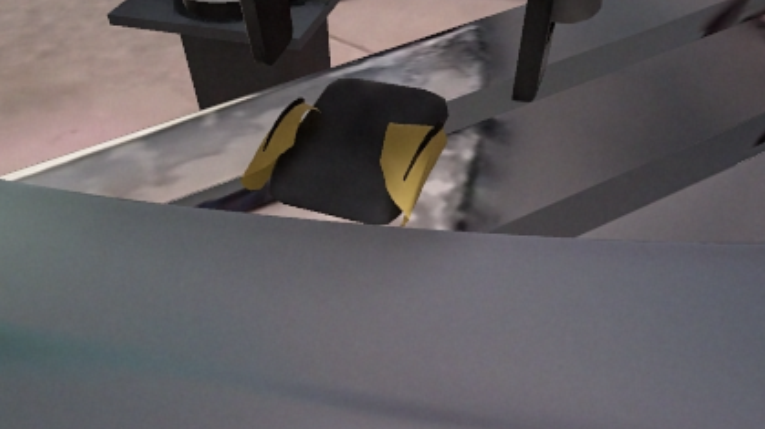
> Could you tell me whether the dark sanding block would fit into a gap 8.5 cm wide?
yes
